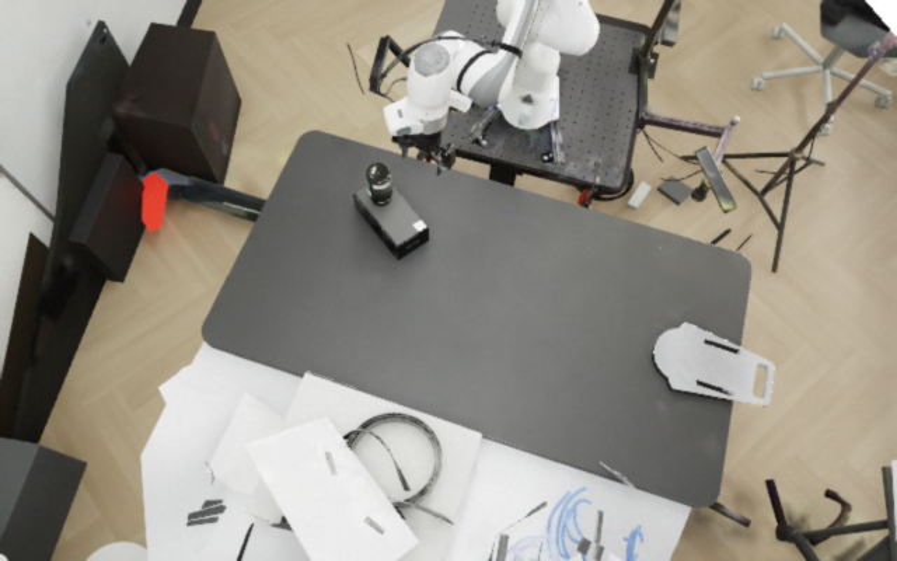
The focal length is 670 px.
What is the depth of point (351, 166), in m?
1.875
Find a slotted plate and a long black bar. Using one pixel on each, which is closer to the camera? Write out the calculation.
Slotted plate: pixel (683, 375), depth ≈ 162.7 cm
Long black bar: pixel (223, 201), depth ≈ 255.6 cm
Comparison: 162.7 < 255.6
Answer: slotted plate
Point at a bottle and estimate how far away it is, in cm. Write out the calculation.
Pixel: (379, 190)
Edges: (379, 162), (379, 201)
Span in the image = 201 − 162 = 39 px
Actual span ≈ 9.9 cm
Depth = focal length × actual span / span in the image = 670 × 9.9 / 39 = 170.1 cm
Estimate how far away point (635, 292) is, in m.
1.739
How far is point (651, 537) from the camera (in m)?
1.509
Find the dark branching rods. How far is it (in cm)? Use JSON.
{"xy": [791, 533], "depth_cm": 213.0}
